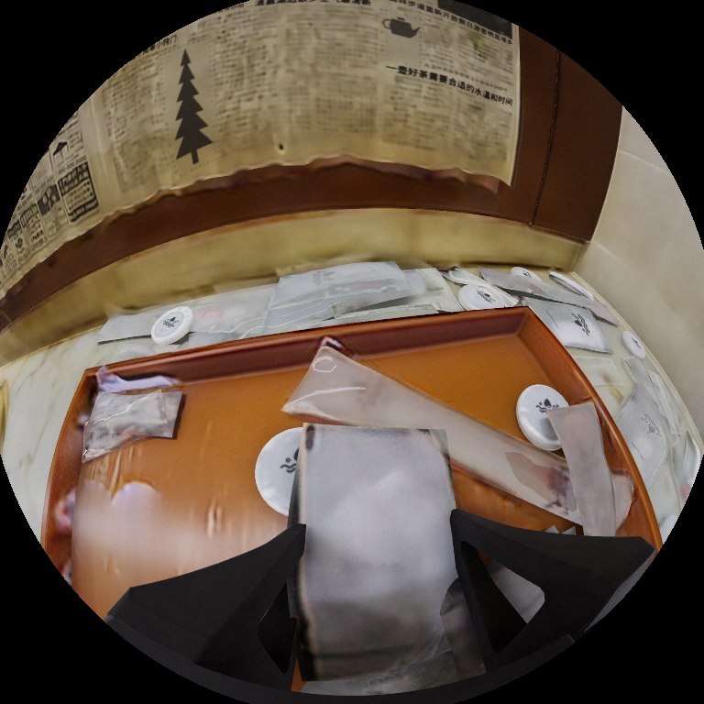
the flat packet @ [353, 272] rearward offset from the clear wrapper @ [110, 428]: 9.5cm
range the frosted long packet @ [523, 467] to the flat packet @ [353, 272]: 17.8cm
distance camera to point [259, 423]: 12.2cm
